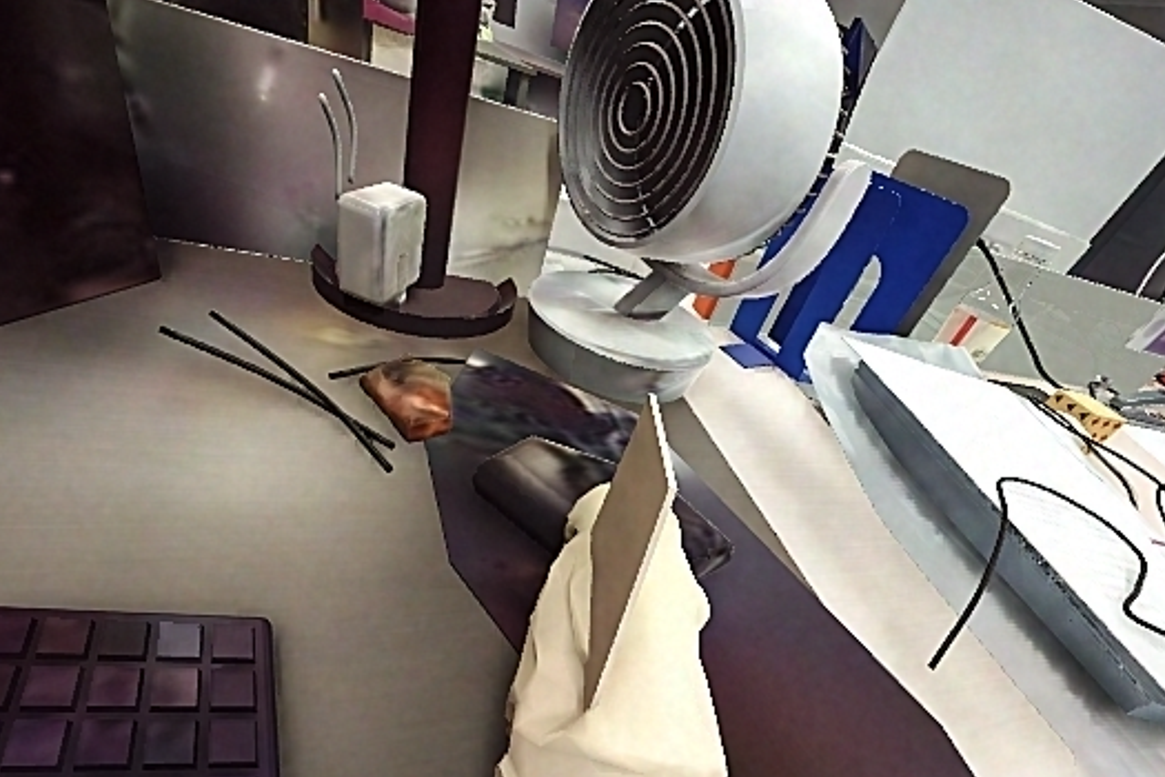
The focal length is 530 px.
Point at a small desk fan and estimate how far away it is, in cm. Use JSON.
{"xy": [720, 189], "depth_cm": 33.3}
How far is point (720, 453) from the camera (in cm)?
42.6
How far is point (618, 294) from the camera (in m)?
0.52
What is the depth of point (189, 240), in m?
0.44
